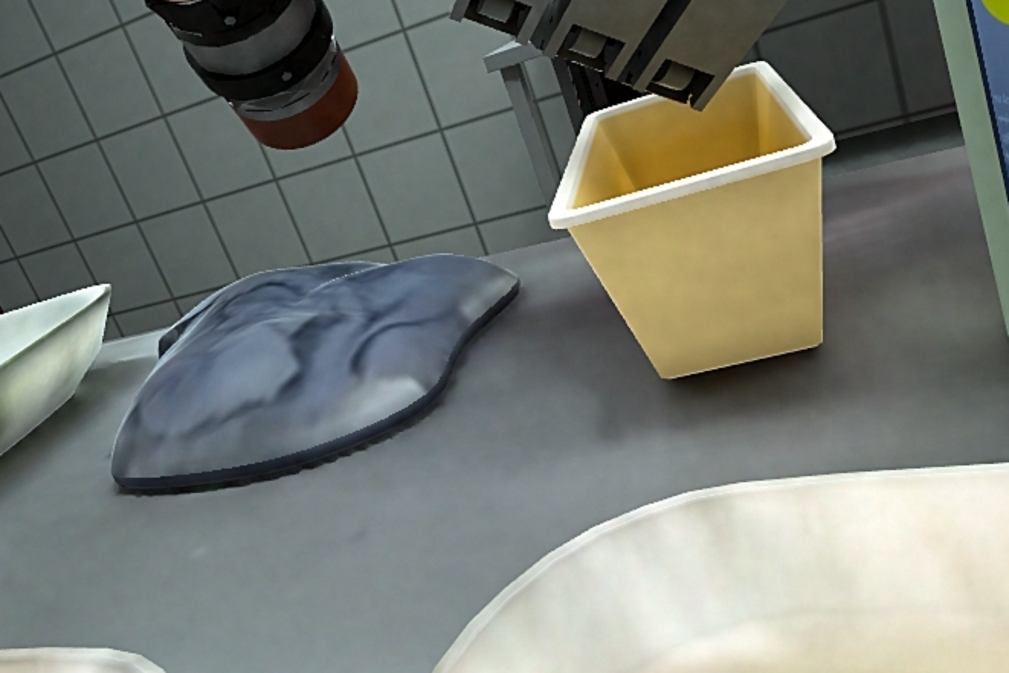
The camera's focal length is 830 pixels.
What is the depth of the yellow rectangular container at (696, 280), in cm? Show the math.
Real size ≈ 5.9 cm
Edges: (591, 264), (821, 192)
Apparent size = √((821 − 591)² + (264 − 192)²) = 241 px
Depth = focal length × real size / apparent size = 830 × 5.9 / 241 = 20.3 cm
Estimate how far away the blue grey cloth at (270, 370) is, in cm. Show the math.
Real size ≈ 12.7 cm
Edges: (134, 398), (482, 329)
Apparent size = √((482 − 134)² + (398 − 329)²) = 355 px
Depth = focal length × real size / apparent size = 830 × 12.7 / 355 = 29.7 cm
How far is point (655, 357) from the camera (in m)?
0.230
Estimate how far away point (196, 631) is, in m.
0.198
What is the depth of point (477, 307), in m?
0.317
